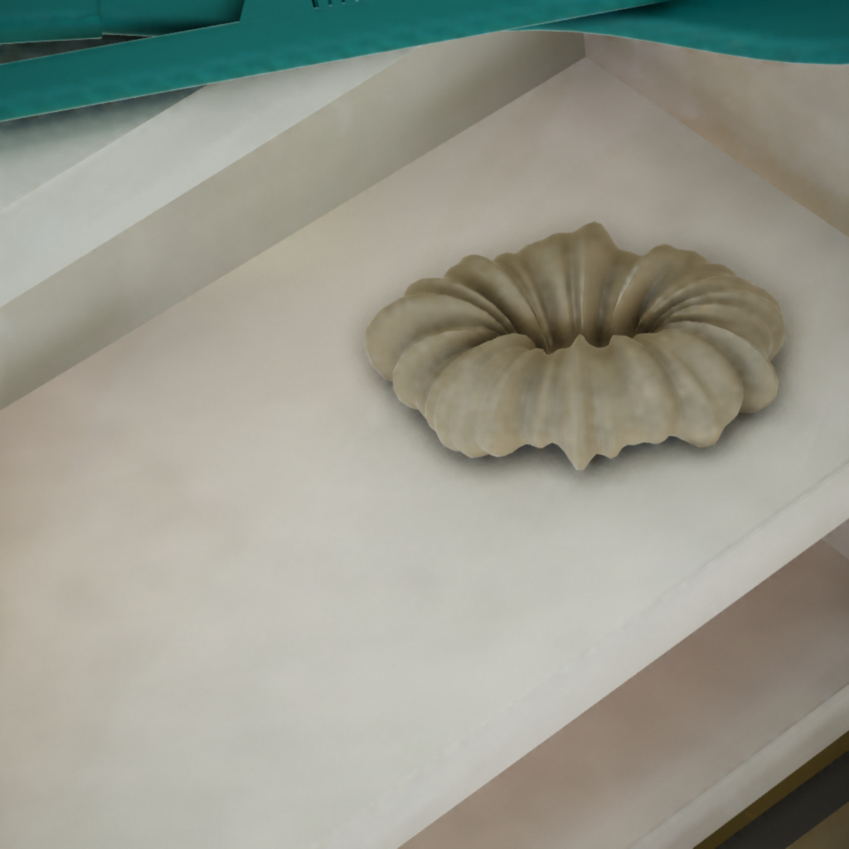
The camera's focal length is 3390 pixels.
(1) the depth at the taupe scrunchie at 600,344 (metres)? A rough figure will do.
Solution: 0.62 meters
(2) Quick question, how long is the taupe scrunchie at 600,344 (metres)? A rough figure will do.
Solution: 0.07 meters
